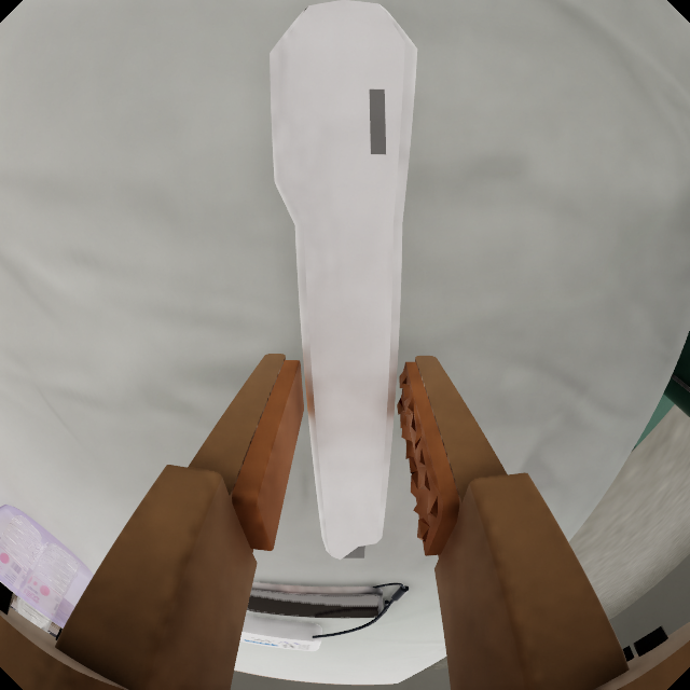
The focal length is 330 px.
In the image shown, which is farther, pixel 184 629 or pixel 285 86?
pixel 285 86

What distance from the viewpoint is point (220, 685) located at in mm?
19

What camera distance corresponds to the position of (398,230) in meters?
0.048

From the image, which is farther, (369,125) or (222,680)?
(369,125)

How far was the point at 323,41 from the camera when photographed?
0.034m

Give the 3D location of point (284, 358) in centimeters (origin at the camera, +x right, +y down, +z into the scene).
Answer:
(-1.2, 0.3, 6.2)

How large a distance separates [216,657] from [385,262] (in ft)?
0.186

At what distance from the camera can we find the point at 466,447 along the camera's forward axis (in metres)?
0.039

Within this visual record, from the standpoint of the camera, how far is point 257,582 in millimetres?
245

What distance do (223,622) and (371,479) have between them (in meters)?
0.049

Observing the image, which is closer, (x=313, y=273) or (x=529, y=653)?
(x=529, y=653)

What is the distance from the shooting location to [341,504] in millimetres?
73

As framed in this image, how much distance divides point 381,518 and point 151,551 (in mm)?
68

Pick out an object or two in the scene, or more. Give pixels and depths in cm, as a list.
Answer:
- black phone (323, 607): 24.9 cm
- white power bank (276, 633): 28.0 cm

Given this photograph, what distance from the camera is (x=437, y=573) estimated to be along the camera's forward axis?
0.118ft

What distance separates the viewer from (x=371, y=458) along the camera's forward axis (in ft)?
0.217

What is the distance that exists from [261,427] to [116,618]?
3.2cm

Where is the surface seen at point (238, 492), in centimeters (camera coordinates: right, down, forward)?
(-1.2, 1.7, 3.3)
